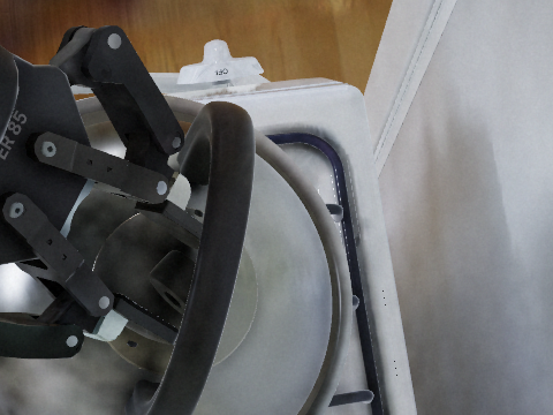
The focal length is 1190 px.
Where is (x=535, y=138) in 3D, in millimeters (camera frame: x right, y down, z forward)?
(152, -40, 704)

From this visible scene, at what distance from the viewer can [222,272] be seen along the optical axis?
428mm

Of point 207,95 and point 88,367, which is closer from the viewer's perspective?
point 88,367

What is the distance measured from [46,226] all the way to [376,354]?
1.142ft

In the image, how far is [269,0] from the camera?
5.876 feet

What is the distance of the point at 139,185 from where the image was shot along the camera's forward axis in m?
0.468

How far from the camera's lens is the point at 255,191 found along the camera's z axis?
55.4 cm

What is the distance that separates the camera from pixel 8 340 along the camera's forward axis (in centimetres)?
43.5

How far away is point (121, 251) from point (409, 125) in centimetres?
62.7

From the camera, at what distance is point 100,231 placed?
1.713 ft

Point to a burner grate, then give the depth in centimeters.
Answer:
[350,254], 74.9 centimeters

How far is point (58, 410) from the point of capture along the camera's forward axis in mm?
523

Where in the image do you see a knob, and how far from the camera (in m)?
[207,70], 0.811 m

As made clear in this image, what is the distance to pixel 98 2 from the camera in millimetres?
1773

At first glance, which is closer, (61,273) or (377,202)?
(61,273)

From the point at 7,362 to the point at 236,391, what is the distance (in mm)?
102

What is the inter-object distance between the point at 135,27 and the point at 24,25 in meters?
0.163

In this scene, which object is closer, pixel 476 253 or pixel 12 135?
pixel 12 135

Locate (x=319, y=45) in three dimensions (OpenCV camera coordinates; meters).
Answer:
(0.064, -0.241, 1.778)
